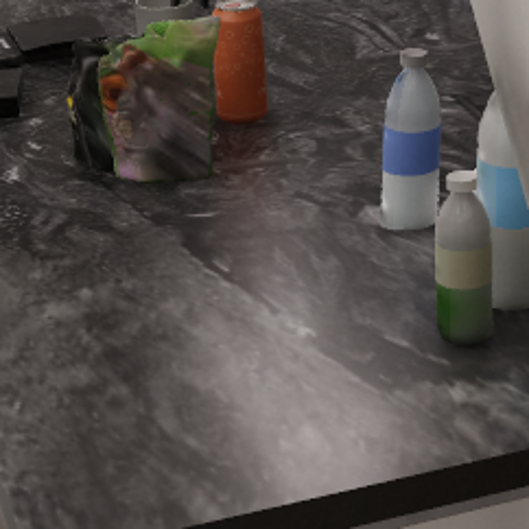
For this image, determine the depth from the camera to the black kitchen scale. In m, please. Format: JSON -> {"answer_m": 2.86}
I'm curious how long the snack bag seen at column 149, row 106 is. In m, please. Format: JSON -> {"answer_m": 0.20}
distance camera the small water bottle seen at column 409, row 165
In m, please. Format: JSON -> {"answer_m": 2.24}
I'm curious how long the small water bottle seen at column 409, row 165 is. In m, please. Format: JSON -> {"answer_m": 0.21}
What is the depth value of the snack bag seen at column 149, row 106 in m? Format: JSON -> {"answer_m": 2.40}
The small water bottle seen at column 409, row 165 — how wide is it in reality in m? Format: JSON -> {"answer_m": 0.06}
